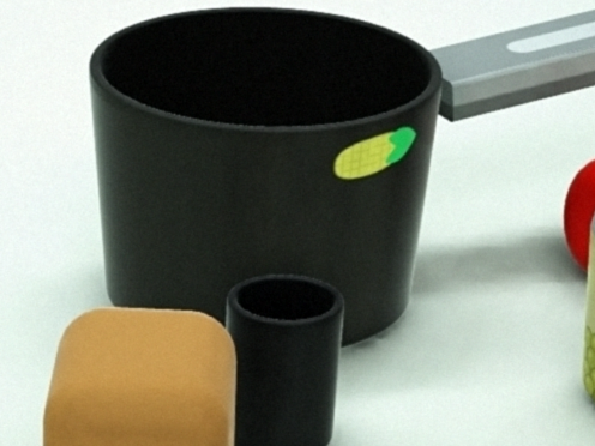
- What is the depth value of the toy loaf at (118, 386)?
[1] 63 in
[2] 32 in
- 2
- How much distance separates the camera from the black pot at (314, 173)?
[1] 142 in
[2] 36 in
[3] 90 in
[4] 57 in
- 2
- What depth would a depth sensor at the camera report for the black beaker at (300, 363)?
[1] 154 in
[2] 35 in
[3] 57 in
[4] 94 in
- 2
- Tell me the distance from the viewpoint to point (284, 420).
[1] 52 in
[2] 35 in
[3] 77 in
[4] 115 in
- 2
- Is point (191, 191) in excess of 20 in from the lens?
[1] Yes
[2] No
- 1
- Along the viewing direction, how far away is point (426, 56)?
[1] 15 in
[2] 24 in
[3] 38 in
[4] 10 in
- 3
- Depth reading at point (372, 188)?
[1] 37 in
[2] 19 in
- 1
